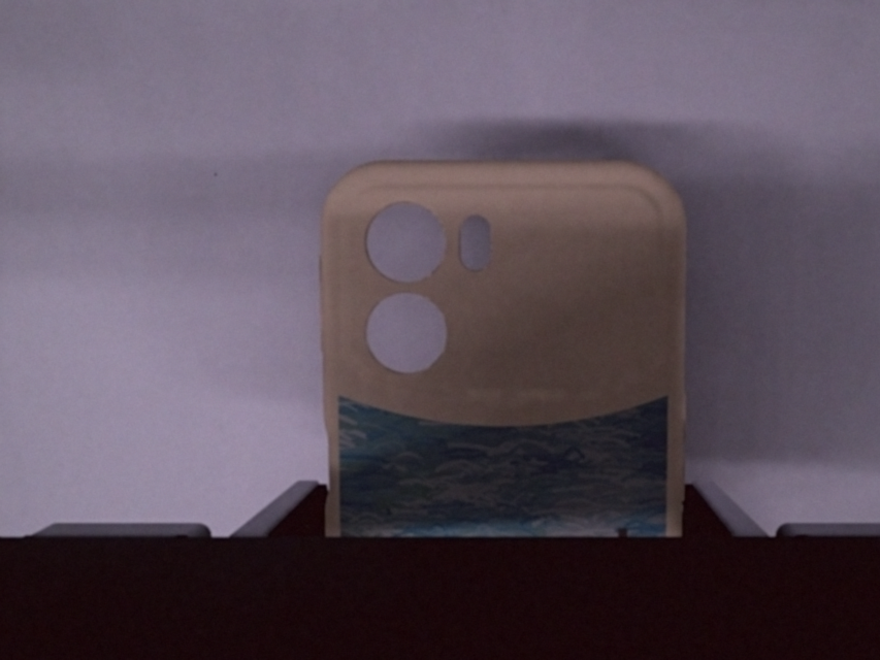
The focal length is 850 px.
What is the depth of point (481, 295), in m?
0.18
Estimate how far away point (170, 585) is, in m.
0.10
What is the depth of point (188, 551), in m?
0.11
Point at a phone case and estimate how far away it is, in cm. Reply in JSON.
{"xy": [565, 281], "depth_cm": 18.4}
